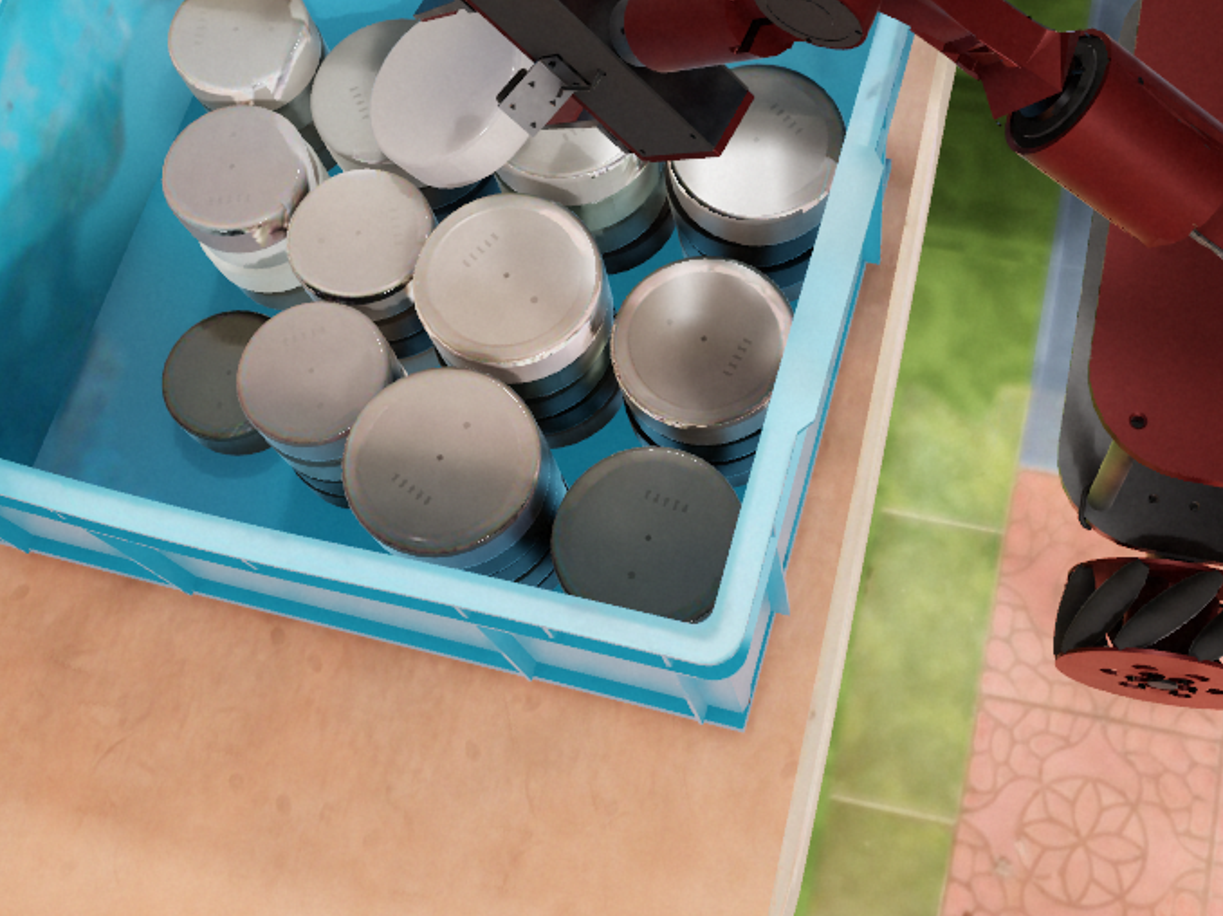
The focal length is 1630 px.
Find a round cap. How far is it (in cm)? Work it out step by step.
Position in the image: (534, 303)
Opposite edges: (469, 202), (554, 373)
Size in the image = sqrt((554 - 469)^2 + (373 - 202)^2) = 191 px
Real size ≈ 11.9 cm
Distance from the camera = focal length * real size / size in the image = 1630 * 11.9 / 191 = 101.6 cm
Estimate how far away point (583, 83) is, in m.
0.879
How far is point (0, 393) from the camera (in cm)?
106.6
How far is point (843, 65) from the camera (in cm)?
104.1
